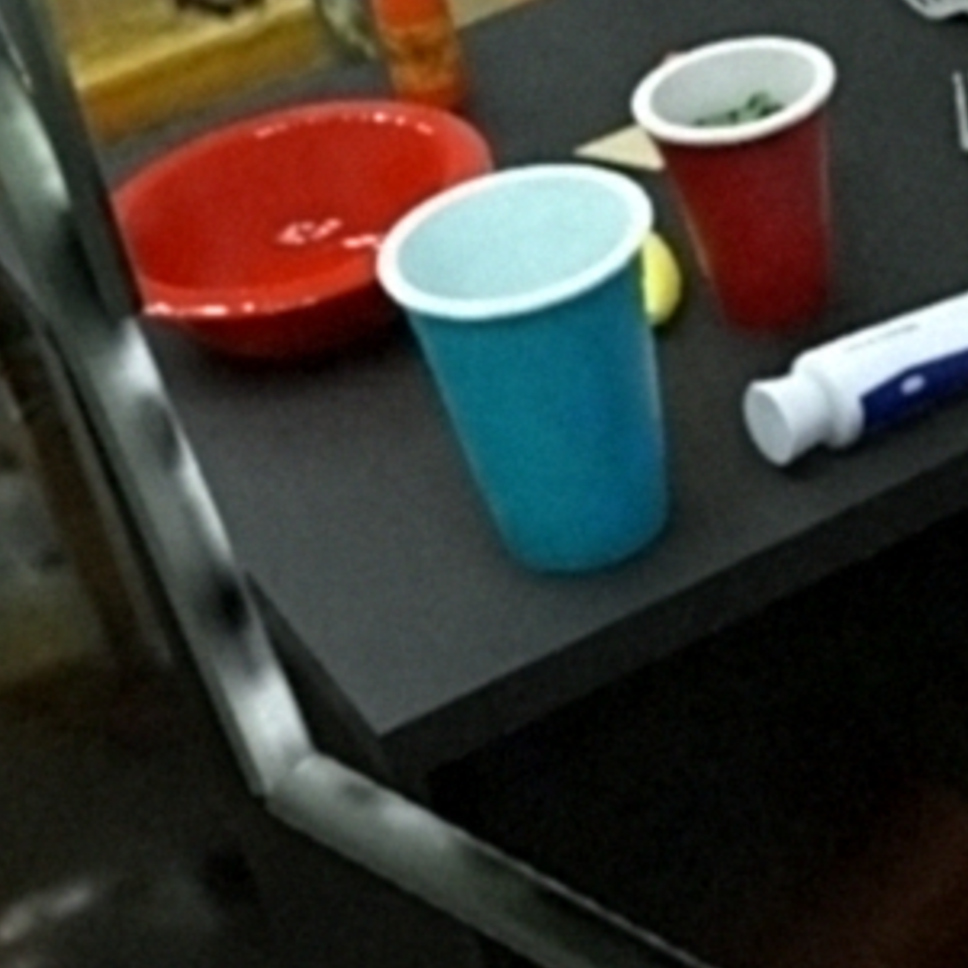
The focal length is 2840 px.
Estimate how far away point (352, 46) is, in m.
2.790
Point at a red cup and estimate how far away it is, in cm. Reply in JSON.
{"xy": [773, 274], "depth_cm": 112.7}
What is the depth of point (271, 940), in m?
2.037
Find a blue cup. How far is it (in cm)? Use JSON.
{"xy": [541, 358], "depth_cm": 97.3}
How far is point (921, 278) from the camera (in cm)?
116.0
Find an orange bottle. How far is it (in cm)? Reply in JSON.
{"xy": [416, 75], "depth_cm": 134.7}
